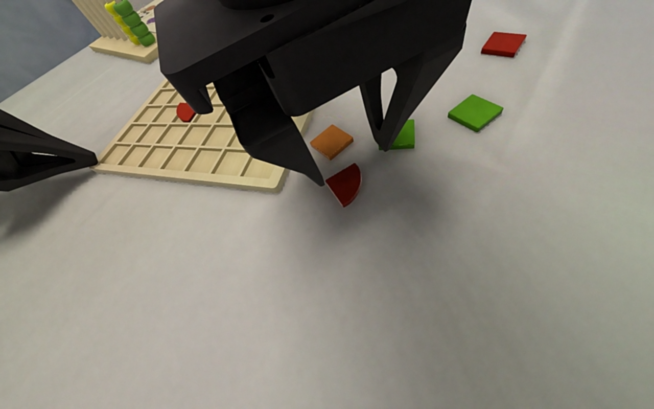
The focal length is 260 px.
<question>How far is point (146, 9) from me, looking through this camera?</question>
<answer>51 cm</answer>
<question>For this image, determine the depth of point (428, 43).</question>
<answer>9 cm</answer>
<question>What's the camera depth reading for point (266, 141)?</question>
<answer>9 cm</answer>
